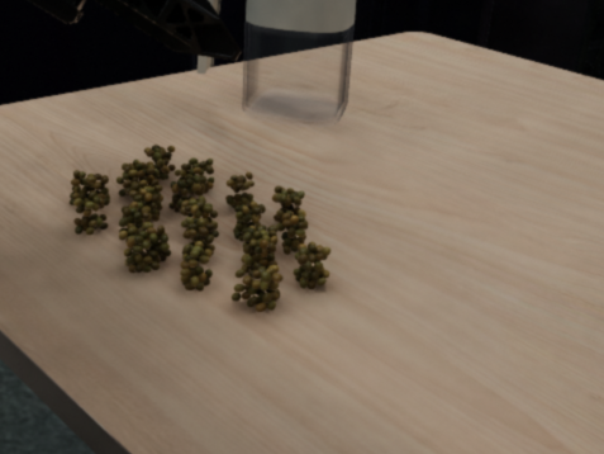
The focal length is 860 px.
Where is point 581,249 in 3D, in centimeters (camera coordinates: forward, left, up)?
(45.7, -14.9, -1.2)

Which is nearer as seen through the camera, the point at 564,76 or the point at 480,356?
the point at 480,356

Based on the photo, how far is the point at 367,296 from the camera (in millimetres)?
399

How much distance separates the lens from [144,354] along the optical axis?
0.35m

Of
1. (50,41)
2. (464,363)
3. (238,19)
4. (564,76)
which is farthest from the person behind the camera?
(238,19)

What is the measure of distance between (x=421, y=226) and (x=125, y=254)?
162mm

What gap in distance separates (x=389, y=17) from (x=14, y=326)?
1.75 m

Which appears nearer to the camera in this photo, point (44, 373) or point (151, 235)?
point (44, 373)

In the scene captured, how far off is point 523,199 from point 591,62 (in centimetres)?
149.7

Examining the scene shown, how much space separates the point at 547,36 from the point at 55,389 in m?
1.69

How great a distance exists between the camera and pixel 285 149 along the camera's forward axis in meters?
0.56

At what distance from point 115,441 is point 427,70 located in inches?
21.29

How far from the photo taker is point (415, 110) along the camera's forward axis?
2.149ft

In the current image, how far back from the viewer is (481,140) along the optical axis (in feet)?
1.98

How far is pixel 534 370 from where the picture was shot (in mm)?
353

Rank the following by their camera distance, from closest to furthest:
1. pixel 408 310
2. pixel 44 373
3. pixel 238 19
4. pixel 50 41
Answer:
pixel 44 373
pixel 408 310
pixel 50 41
pixel 238 19

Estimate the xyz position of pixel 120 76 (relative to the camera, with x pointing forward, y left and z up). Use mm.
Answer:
(1794, 380, 315)

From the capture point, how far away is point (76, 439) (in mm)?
1217

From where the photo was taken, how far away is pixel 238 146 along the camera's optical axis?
1.847 feet

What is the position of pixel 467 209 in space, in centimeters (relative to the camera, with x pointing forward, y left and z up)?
(49.4, -9.6, 1.0)

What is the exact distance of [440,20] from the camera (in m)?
1.96

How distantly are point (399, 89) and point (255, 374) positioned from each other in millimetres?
416

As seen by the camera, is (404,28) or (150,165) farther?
(404,28)
